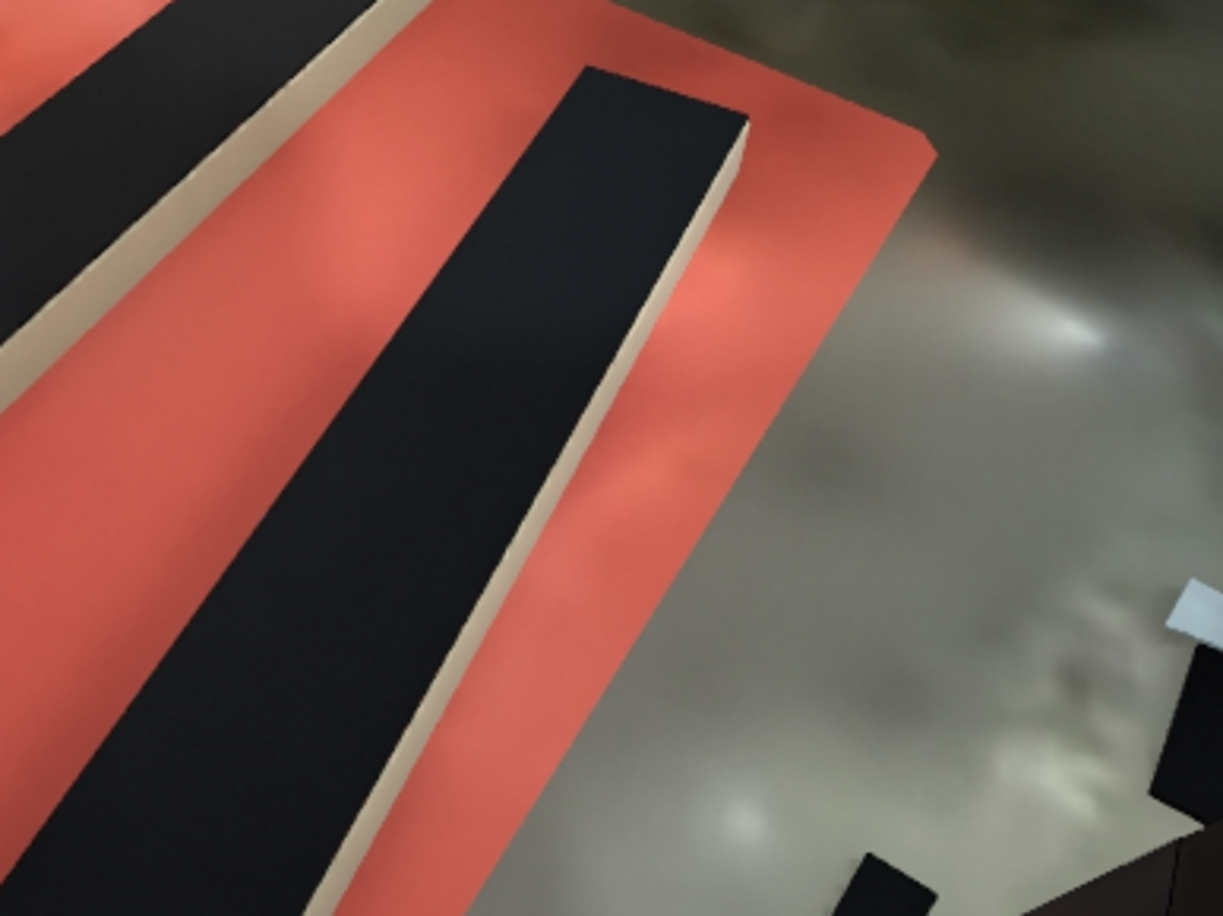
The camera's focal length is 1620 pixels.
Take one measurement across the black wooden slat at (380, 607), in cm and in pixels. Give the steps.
True size: about 4.2 cm
Opposite edges: (259, 521), (466, 669)
Size in pixels = sqrt((466 - 259)^2 + (669 - 521)^2) = 254 px
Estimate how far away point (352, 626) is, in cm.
25.6
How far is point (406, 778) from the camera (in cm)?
25.5
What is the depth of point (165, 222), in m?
0.332
